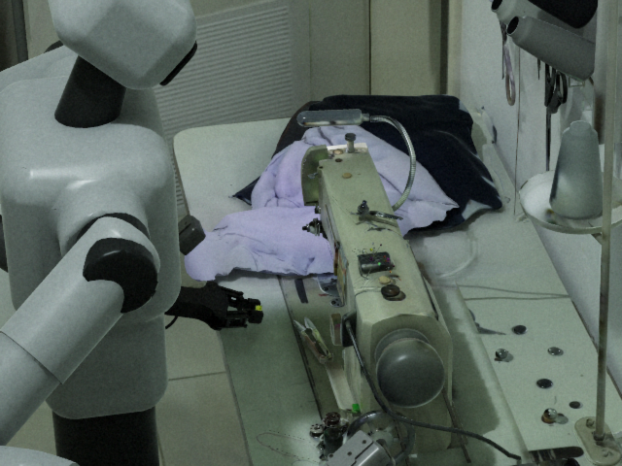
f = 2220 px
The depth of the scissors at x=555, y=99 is 3.1 m.
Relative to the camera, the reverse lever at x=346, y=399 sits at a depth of 2.9 m.
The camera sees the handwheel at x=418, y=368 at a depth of 2.8 m.
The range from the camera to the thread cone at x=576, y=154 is 2.8 m.
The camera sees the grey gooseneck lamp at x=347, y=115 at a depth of 3.1 m.
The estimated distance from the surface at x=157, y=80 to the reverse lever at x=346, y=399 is 0.6 m.
